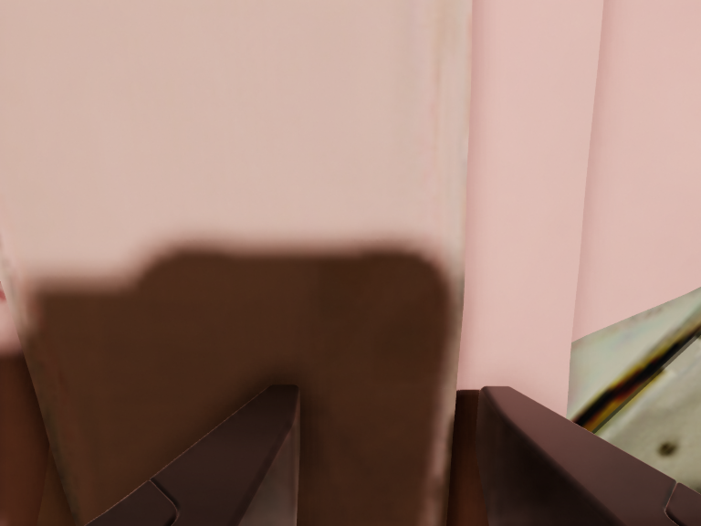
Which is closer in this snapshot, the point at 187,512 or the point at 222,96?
the point at 187,512

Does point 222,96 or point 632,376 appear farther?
point 632,376

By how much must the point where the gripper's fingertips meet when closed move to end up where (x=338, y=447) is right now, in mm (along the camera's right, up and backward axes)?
(-7, -6, -7)

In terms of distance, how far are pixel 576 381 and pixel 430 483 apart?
29 millimetres

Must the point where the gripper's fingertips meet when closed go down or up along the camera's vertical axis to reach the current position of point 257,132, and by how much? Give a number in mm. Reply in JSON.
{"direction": "up", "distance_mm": 40}

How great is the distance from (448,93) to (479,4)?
0.012 meters

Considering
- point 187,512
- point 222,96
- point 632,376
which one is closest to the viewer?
point 187,512

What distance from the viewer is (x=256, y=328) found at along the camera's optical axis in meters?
0.109

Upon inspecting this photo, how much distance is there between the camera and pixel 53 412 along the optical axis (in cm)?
11.4

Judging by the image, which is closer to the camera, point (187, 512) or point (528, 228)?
point (187, 512)

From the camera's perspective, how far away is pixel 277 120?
0.099 m

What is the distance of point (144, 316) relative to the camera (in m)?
0.109

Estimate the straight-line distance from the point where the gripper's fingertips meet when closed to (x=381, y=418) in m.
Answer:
0.006

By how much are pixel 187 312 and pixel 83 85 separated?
34mm

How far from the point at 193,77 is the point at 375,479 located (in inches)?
2.58

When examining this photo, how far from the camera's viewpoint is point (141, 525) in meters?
0.063

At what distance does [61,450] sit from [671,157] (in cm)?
10.1

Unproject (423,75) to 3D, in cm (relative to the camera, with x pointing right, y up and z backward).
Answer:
(0.9, 2.4, -9.7)

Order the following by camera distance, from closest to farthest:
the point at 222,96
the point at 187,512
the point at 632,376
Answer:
the point at 187,512, the point at 222,96, the point at 632,376

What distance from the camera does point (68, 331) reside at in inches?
4.31

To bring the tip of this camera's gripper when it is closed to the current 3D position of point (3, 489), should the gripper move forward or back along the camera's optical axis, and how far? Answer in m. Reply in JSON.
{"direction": "forward", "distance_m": 0.018}

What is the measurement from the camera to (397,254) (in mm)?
105

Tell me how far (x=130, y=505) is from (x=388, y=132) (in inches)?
2.21

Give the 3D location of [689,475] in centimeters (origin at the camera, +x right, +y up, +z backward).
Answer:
(5.7, -3.6, -12.8)

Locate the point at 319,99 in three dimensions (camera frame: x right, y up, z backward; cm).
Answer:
(-0.4, 2.1, -9.8)

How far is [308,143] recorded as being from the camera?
0.100 metres

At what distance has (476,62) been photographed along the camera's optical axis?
0.331 feet
